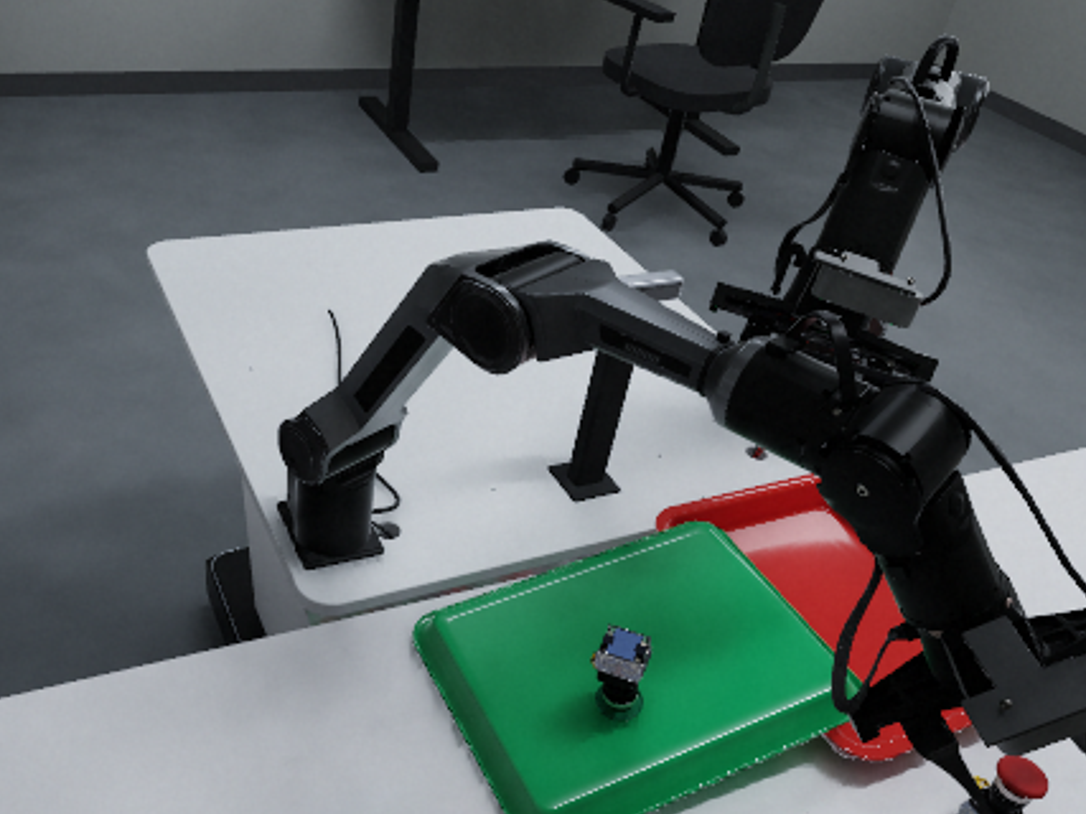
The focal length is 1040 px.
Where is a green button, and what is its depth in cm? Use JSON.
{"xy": [626, 703], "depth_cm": 79.8}
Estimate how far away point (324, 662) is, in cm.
86.9
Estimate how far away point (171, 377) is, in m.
2.442
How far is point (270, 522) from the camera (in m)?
1.001
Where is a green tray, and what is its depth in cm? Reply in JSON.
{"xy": [713, 721], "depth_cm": 81.2}
